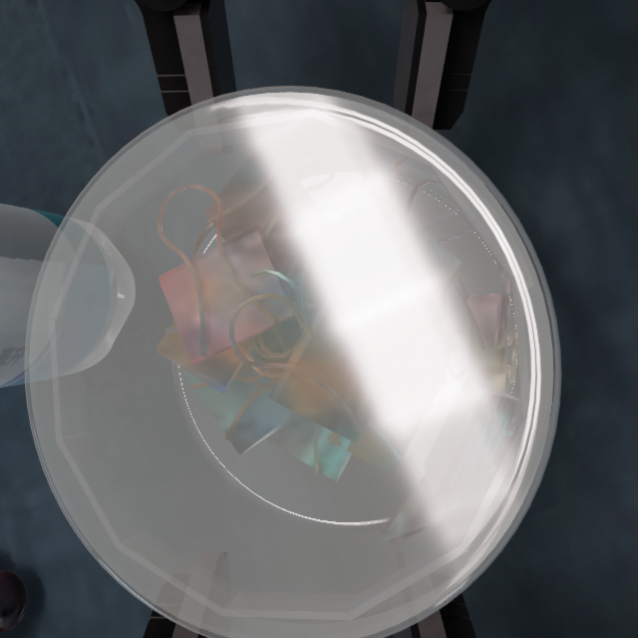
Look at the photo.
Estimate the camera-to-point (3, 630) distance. Its depth is about 24.5cm.
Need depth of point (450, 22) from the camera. The depth is 13.7cm.
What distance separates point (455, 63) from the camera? Approximately 14.9cm.
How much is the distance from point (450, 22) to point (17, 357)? Approximately 13.9cm.
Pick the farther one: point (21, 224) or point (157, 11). Point (21, 224) is deeper.
